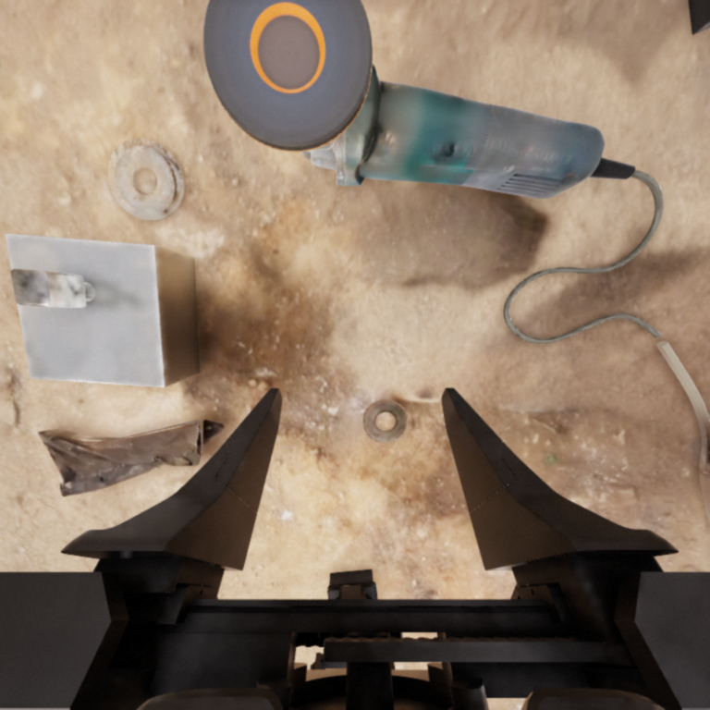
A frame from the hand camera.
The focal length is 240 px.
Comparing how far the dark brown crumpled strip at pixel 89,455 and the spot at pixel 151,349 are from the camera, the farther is the dark brown crumpled strip at pixel 89,455.
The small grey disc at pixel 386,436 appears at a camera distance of 30.7 cm.
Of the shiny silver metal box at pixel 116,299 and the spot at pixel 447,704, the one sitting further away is the shiny silver metal box at pixel 116,299.
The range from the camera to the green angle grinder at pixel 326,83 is 16.0 cm.
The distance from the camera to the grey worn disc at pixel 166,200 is 25.8 cm.
